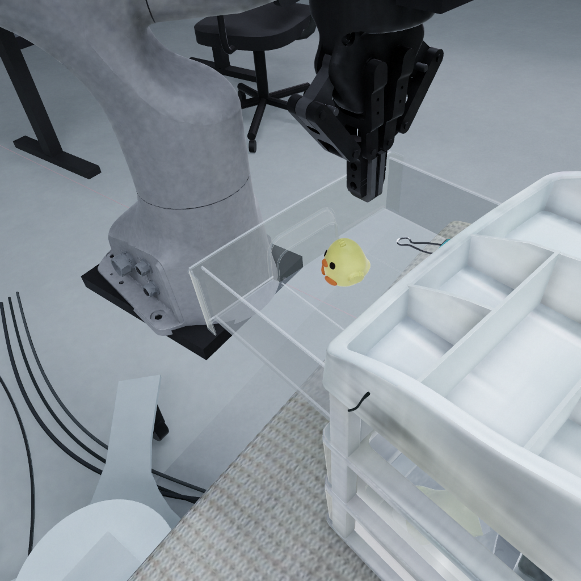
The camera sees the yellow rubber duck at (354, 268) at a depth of 37.0 cm.
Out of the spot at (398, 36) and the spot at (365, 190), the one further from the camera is the spot at (365, 190).
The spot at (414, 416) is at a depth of 20.3 cm.
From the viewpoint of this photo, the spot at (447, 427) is 18.9 cm away.
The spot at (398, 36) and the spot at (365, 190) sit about 10.5 cm from each other.
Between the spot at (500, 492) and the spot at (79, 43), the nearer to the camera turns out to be the spot at (500, 492).
